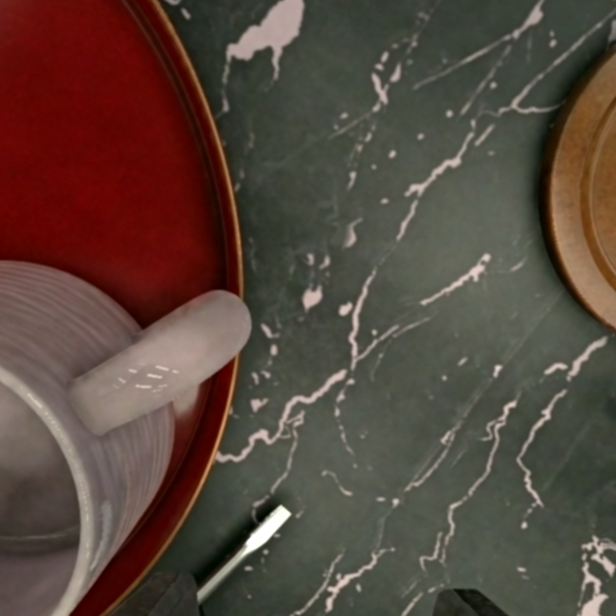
Q: How far is the spot at pixel [151, 494] from me, looking through this camera, in mm?
A: Roughly 239 millimetres.
Q: How far is the pink purple cup seen at [15, 389] from where the picture was taken, in mm?
A: Roughly 173 millimetres.
Q: how far away is the yellow screwdriver seen at [271, 523] from the camera in this shot
Measure in mm.
A: Roughly 264 millimetres.
Q: depth from camera for the spot at pixel [139, 139]
Measure in mm.
A: Roughly 249 millimetres.
Q: Any idea how far the pink purple cup seen at [15, 389] is from the yellow screwdriver seen at [271, 523], in mm?
A: Roughly 119 millimetres.
Q: Give me the range from the camera to the spot at pixel [289, 250]. Measure in mm.
A: Roughly 259 millimetres.
